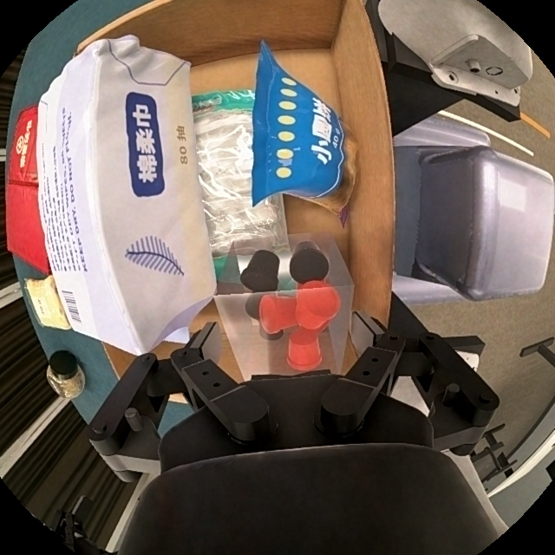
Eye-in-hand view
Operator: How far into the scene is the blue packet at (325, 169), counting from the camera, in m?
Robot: ~0.141m
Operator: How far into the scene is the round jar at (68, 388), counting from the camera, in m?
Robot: ~0.309m
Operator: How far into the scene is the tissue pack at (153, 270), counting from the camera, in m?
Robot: ~0.131m
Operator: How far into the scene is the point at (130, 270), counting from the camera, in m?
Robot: ~0.113m
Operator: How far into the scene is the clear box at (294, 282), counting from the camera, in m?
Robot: ~0.141m
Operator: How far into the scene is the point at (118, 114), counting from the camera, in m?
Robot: ~0.089m
